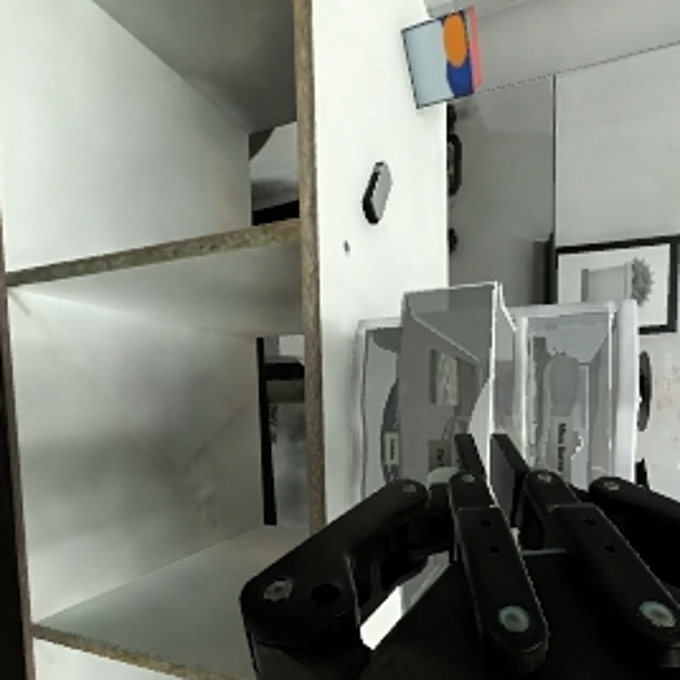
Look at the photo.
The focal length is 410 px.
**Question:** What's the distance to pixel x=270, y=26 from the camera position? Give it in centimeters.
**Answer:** About 53.7 cm

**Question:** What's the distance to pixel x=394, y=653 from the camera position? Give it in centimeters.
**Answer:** About 5.9 cm

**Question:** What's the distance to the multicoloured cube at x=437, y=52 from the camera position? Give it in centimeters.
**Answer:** About 41.8 cm

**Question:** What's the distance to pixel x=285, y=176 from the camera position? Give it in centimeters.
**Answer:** About 105.1 cm

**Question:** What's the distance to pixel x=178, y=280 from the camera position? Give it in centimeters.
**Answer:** About 37.3 cm

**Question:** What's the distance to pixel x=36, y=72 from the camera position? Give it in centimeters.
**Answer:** About 48.4 cm

